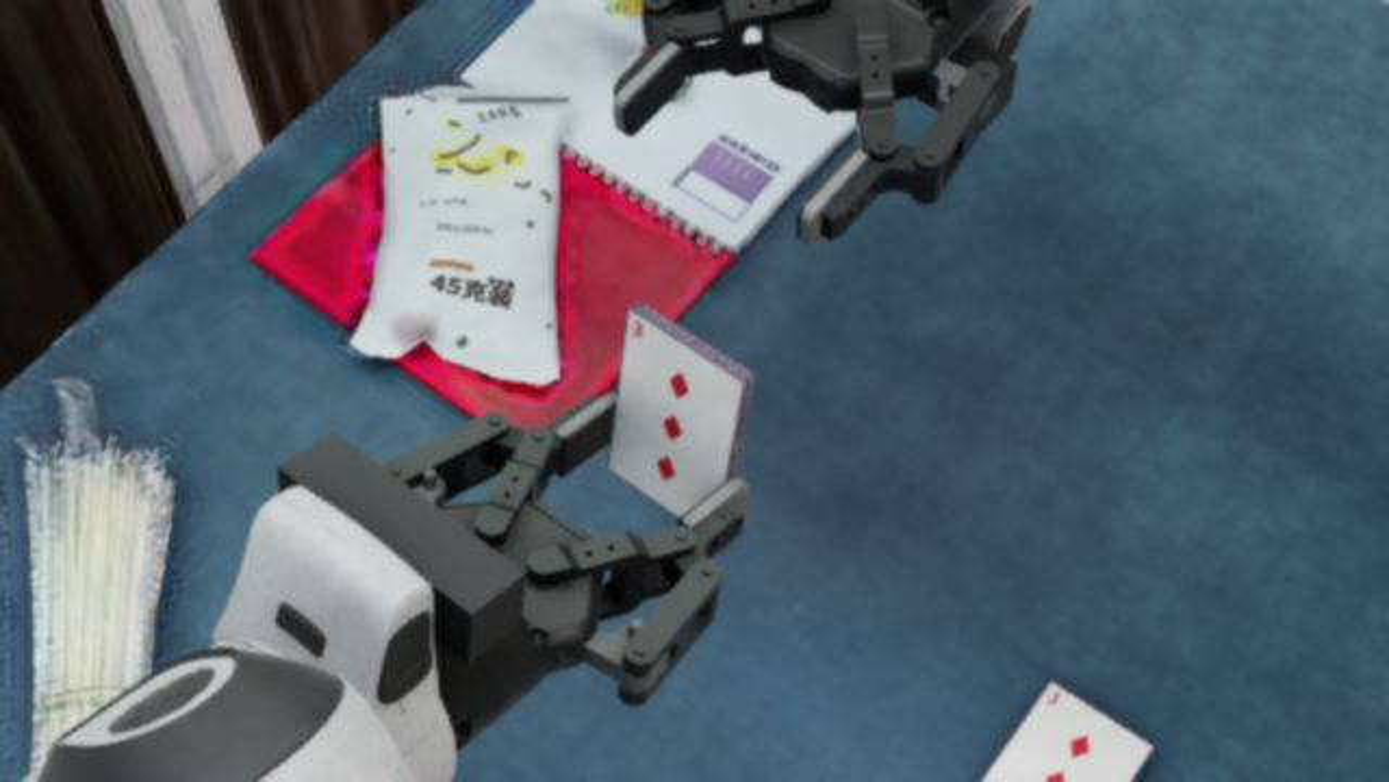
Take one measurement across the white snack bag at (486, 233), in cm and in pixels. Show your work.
Actual size ≈ 10.1 cm
Edge pixels: (384, 223), (557, 241)
Size in pixels = sqrt((557 - 384)^2 + (241 - 223)^2) = 174 px
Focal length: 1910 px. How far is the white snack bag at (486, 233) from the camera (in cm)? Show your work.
Distance = focal length * actual size / size in pixels = 1910 * 10.1 / 174 = 110.9 cm
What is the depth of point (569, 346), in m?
1.06
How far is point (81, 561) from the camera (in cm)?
96.0
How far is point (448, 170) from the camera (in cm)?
109.7
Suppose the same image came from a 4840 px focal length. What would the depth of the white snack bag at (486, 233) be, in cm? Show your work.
Distance = focal length * actual size / size in pixels = 4840 * 10.1 / 174 = 280.9 cm
